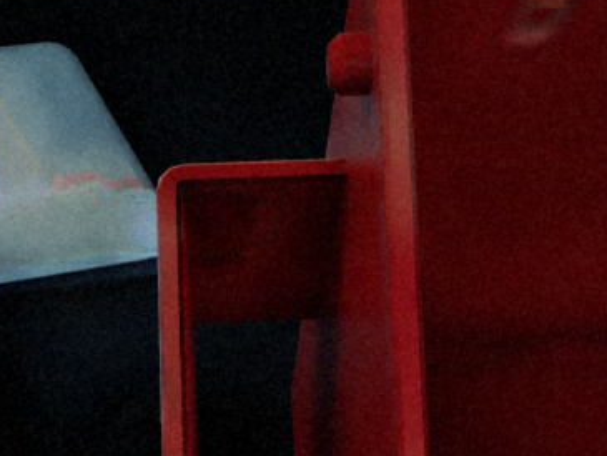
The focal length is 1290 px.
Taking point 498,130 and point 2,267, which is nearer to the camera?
point 498,130

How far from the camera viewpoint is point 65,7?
402mm

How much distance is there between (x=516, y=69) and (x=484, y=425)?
0.331ft

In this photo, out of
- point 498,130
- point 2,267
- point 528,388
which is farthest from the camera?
point 2,267

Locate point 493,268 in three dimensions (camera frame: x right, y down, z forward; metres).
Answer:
(0.028, 0.006, 0.195)

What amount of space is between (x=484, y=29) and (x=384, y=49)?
0.042m

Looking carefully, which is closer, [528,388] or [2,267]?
[528,388]

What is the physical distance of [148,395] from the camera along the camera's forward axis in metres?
0.347

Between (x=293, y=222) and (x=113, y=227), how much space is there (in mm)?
239

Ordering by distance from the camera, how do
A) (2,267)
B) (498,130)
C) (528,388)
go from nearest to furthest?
(498,130) < (528,388) < (2,267)

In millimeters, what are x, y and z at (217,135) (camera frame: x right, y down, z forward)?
(-26, -28, 392)

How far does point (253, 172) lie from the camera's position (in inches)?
4.53

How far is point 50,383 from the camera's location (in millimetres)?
363

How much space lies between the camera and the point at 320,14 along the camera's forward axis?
407 mm

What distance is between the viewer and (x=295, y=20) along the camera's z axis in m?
0.406

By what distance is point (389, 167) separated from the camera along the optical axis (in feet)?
0.296

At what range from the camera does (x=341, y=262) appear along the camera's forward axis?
12.4 centimetres

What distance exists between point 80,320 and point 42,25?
96 millimetres

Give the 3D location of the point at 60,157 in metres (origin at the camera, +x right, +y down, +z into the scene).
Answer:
(-0.069, -0.020, 0.364)

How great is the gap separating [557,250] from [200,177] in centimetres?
8.8

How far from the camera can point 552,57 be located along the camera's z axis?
0.137 m

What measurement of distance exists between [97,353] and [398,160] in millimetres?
287
